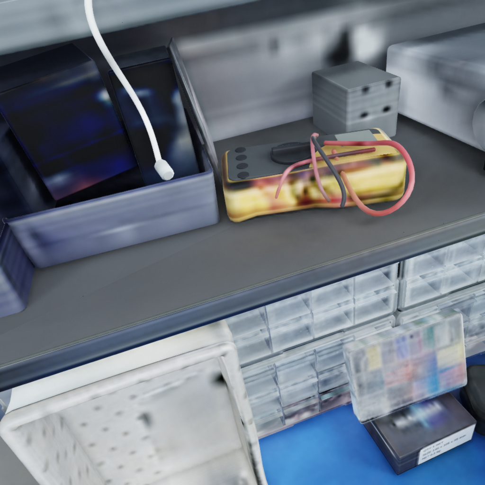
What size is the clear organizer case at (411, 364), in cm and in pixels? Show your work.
Physical size ≈ 19.7 cm
Edges: (349, 386), (465, 346)
Size in the image = sqrt((465 - 349)^2 + (386 - 346)^2) = 123 px
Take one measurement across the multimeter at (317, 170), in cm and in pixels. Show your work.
Physical size ≈ 7.5 cm
Edges: (314, 132), (321, 207)
Size in the image = sqrt((321 - 314)^2 + (207 - 132)^2) = 75 px
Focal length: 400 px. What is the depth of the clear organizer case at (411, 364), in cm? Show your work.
Distance from the camera = focal length * physical size / size in the image = 400 * 19.7 / 123 = 64.1 cm
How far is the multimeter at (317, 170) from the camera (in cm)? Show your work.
Distance from the camera = focal length * physical size / size in the image = 400 * 7.5 / 75 = 40.0 cm
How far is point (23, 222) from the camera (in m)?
0.36
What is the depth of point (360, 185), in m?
0.38
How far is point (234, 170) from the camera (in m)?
0.40
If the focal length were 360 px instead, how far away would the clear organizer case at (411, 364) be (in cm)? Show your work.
Distance from the camera = focal length * physical size / size in the image = 360 * 19.7 / 123 = 57.7 cm
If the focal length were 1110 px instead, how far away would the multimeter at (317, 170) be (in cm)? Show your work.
Distance from the camera = focal length * physical size / size in the image = 1110 * 7.5 / 75 = 111.0 cm
